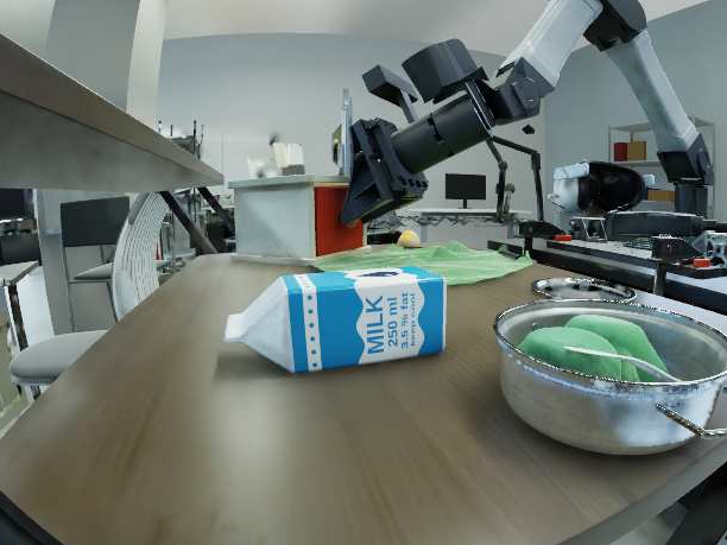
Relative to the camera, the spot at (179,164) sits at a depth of twenty-nine centimetres.
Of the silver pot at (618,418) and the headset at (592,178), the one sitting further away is the headset.
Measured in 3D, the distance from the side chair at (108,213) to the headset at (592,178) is one hundred eighty-seven centimetres.
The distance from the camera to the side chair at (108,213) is one hundred fifty-nine centimetres.
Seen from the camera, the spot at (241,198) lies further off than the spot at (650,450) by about forty-three centimetres.
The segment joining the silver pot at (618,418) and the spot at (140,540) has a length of thirteen centimetres.
